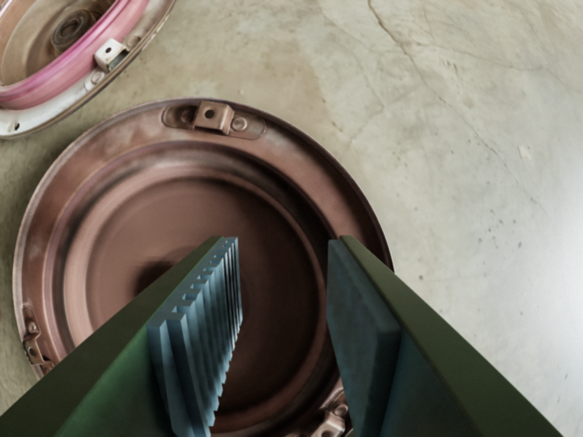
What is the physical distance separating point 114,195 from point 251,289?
8.8cm

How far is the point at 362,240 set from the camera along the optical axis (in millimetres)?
127

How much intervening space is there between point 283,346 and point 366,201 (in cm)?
8.7

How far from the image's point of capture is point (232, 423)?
0.130m

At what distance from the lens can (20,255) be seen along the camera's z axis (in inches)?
4.41

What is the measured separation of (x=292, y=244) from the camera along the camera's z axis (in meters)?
0.152

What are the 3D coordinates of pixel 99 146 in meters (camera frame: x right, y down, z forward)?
(-0.094, -0.035, 0.123)

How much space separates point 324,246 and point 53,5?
300mm

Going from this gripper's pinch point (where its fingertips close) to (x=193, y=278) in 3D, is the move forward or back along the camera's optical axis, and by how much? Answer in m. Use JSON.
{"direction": "back", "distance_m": 0.032}

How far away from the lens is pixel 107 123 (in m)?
0.121

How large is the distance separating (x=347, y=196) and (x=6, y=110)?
22.4 centimetres

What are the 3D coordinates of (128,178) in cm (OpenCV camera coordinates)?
(-7.9, -1.9, 13.1)

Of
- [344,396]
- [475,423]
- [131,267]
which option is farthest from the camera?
[131,267]

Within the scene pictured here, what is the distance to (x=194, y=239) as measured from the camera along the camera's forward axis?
6.08 inches

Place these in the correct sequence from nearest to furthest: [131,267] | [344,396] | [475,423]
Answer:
[475,423] → [344,396] → [131,267]

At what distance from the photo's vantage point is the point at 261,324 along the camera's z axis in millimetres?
151

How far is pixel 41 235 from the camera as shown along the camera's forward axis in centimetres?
11.6

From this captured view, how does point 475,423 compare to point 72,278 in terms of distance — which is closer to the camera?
point 475,423

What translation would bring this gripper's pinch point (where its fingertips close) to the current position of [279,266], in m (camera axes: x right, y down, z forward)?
(-0.003, 0.008, 0.074)

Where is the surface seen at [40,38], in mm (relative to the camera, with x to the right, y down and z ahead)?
(-214, -153, 159)

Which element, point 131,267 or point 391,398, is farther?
point 131,267

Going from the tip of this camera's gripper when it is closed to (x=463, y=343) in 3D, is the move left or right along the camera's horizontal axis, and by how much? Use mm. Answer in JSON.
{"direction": "right", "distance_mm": 21}

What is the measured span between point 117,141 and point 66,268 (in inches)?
2.83

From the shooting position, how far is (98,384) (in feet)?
0.065

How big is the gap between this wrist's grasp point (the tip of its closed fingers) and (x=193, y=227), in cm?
9.0

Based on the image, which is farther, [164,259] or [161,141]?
[164,259]

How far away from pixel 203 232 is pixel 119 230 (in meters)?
0.049
